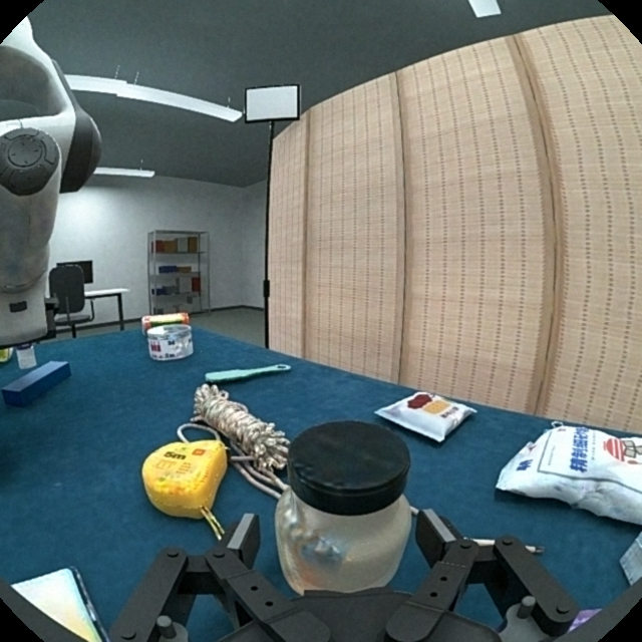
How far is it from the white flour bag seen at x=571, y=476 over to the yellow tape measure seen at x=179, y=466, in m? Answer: 0.322 m
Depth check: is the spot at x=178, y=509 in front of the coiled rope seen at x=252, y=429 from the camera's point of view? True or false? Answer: true
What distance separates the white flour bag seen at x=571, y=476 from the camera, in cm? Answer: 15.2 cm
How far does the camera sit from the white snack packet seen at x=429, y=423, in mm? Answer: 300 mm
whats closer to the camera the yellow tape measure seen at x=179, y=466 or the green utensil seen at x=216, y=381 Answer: the yellow tape measure
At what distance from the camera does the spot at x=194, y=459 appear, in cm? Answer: 20.7 cm
